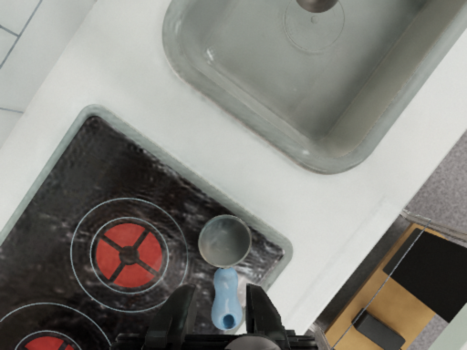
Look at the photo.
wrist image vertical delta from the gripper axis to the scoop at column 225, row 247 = 25 millimetres up
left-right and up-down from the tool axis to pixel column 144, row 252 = 60 millimetres left / 19 millimetres up
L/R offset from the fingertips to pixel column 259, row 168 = 28 millimetres right
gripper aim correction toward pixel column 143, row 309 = 62 millimetres left / 27 millimetres down
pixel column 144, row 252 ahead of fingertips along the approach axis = 33 millimetres
